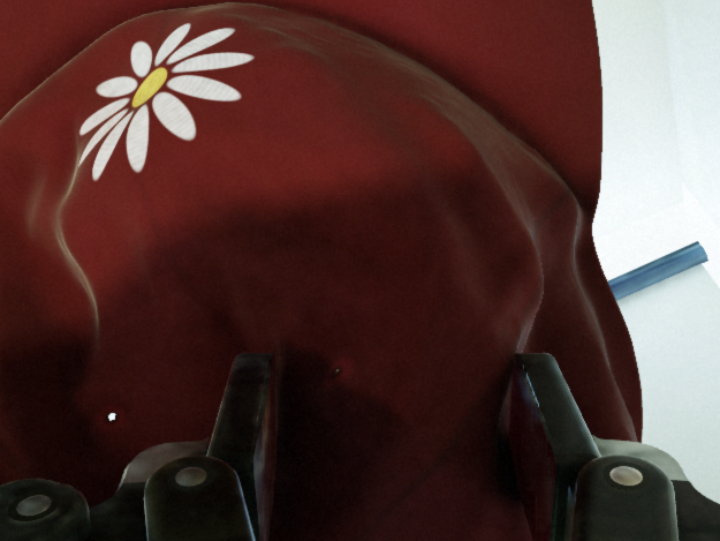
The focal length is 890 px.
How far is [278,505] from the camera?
0.149 meters

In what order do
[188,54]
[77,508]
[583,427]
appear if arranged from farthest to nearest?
[188,54] → [583,427] → [77,508]

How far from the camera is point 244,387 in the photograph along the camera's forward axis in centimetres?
14.3

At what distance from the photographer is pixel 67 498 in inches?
4.33

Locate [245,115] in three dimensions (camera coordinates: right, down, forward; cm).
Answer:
(-2.2, -3.0, 17.3)

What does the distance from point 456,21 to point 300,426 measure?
106mm

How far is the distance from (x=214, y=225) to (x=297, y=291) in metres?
0.022

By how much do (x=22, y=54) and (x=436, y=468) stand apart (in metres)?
0.160

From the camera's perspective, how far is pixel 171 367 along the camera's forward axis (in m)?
0.179

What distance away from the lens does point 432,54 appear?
0.684ft

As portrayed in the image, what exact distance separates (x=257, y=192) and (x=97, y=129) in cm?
4.8

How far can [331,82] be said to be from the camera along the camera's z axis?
0.177m

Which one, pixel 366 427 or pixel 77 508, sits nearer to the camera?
pixel 77 508

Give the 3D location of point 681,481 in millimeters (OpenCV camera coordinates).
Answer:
(44, 29, 123)

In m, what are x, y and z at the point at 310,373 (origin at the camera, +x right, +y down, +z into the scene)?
(-0.009, 0.018, 0.155)

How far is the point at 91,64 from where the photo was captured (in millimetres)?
208

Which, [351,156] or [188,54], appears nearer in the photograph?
[351,156]

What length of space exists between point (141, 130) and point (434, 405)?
0.085m

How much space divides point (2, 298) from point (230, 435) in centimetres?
9.6

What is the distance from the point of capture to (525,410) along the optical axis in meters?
0.145

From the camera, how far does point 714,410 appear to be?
541 millimetres

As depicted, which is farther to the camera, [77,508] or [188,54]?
[188,54]

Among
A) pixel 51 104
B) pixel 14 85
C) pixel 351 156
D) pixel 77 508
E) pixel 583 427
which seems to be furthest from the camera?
pixel 14 85
